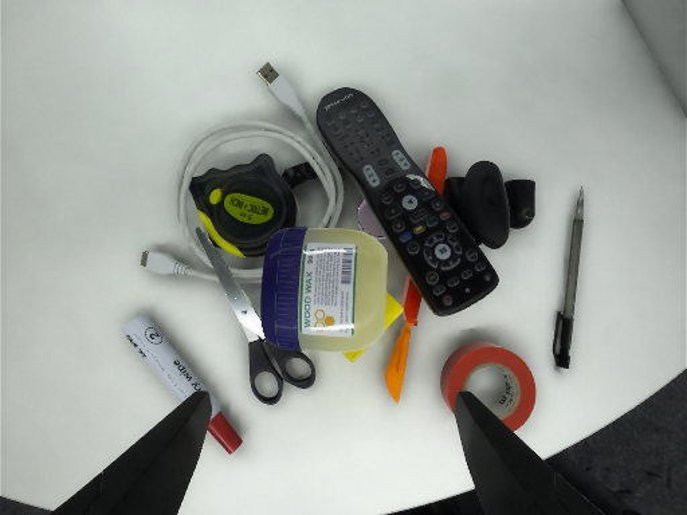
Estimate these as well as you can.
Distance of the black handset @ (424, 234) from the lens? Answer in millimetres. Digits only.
219
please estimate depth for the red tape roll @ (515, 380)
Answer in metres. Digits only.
0.24
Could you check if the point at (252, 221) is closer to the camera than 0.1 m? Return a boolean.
False
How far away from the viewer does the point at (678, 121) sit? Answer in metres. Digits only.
0.27
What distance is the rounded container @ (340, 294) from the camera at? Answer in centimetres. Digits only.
17
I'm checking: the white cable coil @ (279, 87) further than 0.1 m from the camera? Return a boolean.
True
